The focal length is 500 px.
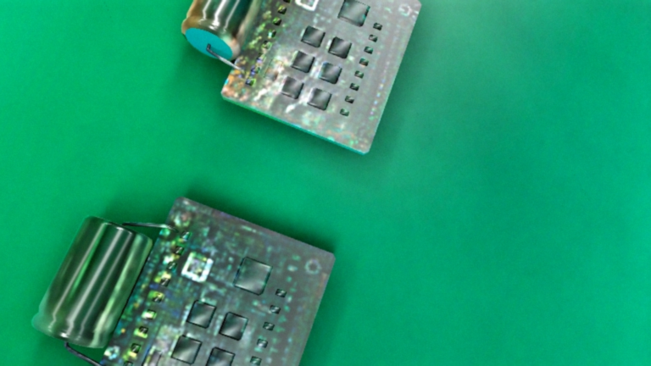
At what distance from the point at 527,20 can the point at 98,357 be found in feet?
0.520

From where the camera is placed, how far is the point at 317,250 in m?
0.127

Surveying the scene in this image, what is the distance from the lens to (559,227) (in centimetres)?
14.4

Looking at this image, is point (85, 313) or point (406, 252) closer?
point (85, 313)

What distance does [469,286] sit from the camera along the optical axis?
13.6 cm

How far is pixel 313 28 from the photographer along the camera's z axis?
141mm

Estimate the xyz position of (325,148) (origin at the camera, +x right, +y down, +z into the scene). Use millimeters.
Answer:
(0, -10, 142)

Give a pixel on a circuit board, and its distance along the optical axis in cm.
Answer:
(183, 301), 11.9 cm

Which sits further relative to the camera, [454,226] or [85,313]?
[454,226]

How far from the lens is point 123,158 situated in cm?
13.4

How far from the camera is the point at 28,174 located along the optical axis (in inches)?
5.13

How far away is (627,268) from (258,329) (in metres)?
0.106

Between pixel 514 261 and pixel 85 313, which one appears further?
pixel 514 261

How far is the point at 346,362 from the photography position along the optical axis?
128 millimetres

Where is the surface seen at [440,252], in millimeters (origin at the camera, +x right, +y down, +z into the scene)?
(32, 19, 138)

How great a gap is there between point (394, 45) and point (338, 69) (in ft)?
0.063

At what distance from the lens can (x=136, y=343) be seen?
0.378 ft

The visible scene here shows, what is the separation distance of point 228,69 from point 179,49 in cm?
1.5
